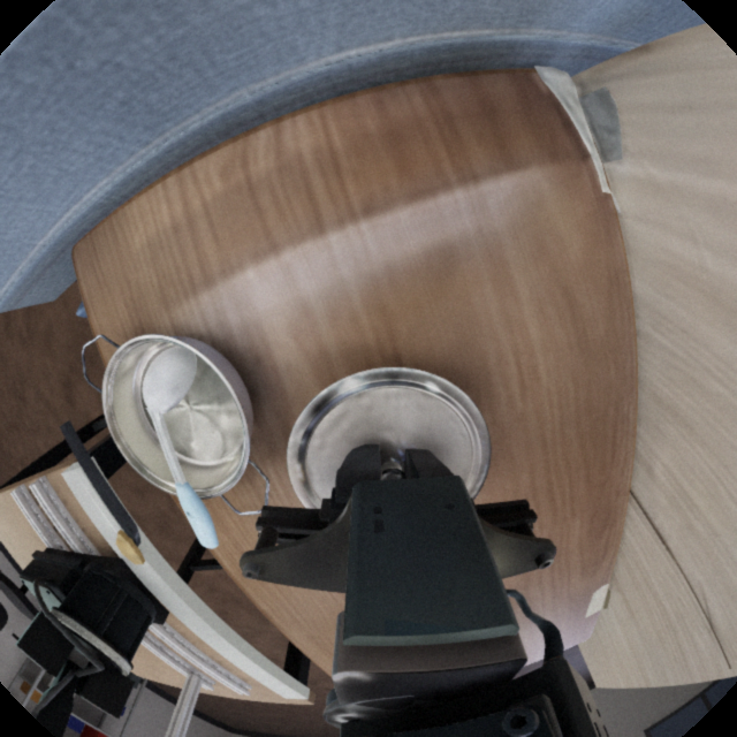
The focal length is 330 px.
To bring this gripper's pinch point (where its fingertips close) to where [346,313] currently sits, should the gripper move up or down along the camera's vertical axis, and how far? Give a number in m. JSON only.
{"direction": "up", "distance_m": 0.073}

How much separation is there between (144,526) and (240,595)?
534 millimetres

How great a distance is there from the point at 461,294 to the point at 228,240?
12.8 cm

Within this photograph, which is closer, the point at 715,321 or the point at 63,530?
the point at 715,321

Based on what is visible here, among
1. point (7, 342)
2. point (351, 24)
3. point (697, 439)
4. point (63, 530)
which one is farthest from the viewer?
point (7, 342)

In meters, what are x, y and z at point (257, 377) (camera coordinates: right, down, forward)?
(-0.063, 0.005, 0.182)

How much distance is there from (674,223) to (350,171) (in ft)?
0.570

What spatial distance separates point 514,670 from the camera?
0.113 ft

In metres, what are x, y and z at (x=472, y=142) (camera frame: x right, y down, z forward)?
(0.056, -0.121, 0.144)

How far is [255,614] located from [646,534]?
1699 millimetres

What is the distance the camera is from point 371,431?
0.146 meters

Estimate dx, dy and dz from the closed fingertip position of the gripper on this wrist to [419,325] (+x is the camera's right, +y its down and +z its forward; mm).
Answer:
(16, -68, 25)

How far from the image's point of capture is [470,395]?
18.4cm

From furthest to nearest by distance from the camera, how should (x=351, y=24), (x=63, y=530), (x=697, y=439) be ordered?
(x=63, y=530)
(x=697, y=439)
(x=351, y=24)

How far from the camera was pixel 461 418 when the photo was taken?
147 mm

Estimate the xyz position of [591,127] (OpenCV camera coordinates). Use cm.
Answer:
(13.6, -14.8, 13.3)

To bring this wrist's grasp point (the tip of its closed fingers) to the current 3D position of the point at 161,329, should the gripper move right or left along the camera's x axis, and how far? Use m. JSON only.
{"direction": "left", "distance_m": 0.136}

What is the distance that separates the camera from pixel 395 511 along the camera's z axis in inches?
2.59

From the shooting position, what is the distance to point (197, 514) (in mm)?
162

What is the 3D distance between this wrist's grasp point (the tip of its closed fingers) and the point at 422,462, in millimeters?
27

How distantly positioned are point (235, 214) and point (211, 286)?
42 millimetres

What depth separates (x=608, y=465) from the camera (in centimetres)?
20.1

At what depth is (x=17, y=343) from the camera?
0.869 metres

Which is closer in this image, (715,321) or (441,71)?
(715,321)

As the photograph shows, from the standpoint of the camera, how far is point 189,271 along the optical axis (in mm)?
165

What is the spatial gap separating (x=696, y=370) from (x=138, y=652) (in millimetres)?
831

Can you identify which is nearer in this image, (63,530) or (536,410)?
(536,410)
